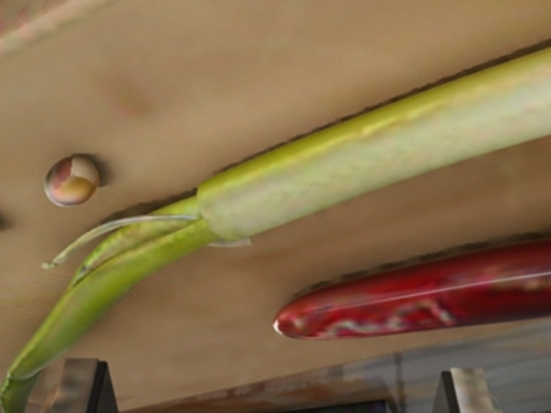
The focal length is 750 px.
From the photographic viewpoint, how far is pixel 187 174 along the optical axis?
0.205m

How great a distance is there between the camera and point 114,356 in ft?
1.076

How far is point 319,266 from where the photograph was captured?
257 millimetres

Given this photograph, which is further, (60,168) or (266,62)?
(60,168)

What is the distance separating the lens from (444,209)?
226 mm

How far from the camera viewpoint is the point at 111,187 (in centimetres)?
21.0

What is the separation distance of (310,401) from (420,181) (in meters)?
0.275

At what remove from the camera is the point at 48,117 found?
182 mm

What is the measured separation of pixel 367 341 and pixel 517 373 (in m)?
0.142

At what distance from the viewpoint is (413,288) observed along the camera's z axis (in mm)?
238

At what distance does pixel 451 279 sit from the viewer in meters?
0.233

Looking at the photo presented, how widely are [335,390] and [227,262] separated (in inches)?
8.32

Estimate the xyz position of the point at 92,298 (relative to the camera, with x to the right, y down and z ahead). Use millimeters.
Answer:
(-60, 30, 244)

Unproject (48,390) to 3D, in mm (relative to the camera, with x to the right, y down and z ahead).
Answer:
(-112, 90, 367)

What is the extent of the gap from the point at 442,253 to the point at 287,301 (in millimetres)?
63

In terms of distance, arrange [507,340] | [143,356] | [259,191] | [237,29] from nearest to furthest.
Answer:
[237,29] → [259,191] → [143,356] → [507,340]

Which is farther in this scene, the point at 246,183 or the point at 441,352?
the point at 441,352

